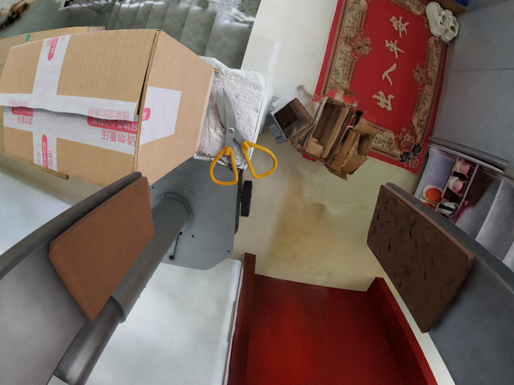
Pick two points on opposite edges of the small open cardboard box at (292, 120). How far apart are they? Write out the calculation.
Physical size ≈ 15.9 cm
Edge pixels: (272, 134), (307, 110)
Apparent size = √((307 − 272)² + (134 − 110)²) = 42 px
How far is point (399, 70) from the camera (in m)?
1.035
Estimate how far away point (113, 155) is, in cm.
17.1
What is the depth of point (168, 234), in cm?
77.3
